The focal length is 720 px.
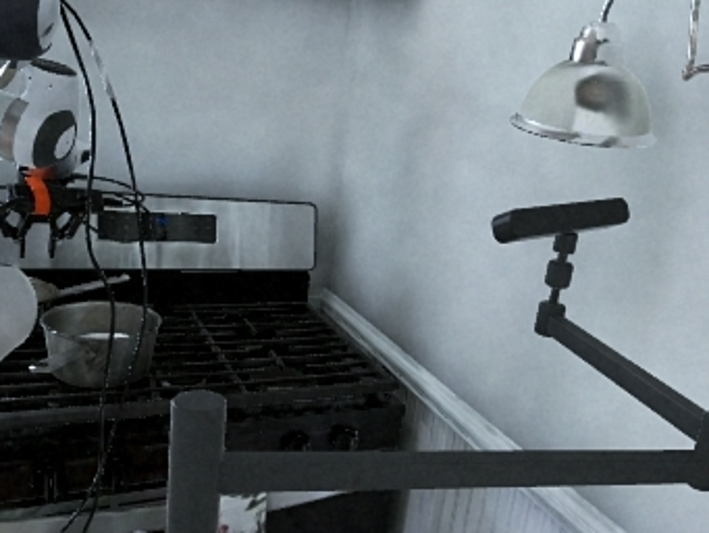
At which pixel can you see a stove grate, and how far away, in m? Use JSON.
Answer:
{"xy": [263, 398], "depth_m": 1.312}

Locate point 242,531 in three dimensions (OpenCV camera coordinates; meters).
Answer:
(-0.194, 0.470, 1.289)

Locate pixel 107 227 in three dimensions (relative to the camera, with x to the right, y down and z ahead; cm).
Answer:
(-53.2, -8.0, 167.9)

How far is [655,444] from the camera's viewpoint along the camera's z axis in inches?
36.82

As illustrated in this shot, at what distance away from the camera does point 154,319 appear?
138.2cm

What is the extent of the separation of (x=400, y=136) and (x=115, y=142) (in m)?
0.66

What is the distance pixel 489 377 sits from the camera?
4.314 feet

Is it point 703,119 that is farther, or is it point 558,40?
point 558,40

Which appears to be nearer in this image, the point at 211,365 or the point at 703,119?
the point at 703,119

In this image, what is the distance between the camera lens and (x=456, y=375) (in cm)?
142.4

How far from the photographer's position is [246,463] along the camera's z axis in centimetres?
46.1

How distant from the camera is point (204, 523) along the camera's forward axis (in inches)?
18.10

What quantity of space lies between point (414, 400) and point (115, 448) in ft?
2.06

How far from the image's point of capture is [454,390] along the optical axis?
1.43m

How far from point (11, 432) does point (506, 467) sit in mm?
955

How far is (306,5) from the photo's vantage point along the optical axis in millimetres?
1858

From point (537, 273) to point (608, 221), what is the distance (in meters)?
0.44

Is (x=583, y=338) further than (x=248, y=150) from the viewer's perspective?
No
